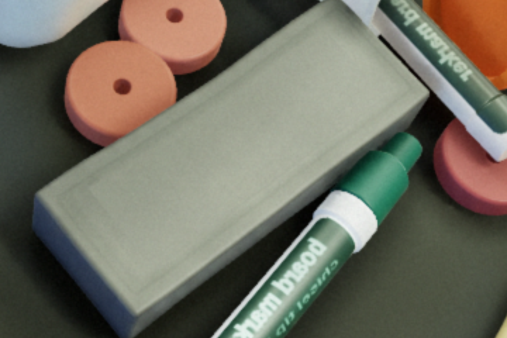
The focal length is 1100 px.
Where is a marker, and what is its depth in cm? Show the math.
Location: (497, 126)
Edges: (429, 88), (464, 54)
Span in pixels = sqrt((464 - 429)^2 + (88 - 54)^2) = 49 px
Physical span ≈ 1.6 cm
Distance = focal length * physical span / span in pixels = 1100 * 1.6 / 49 = 35.9 cm
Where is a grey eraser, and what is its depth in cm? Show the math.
Location: (314, 97)
Edges: (183, 97), (280, 225)
Span in pixels = sqrt((280 - 183)^2 + (225 - 97)^2) = 161 px
Physical span ≈ 5.1 cm
Distance = focal length * physical span / span in pixels = 1100 * 5.1 / 161 = 34.8 cm
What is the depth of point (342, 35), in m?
0.37
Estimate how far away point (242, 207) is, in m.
0.33
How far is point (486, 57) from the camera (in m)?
0.39
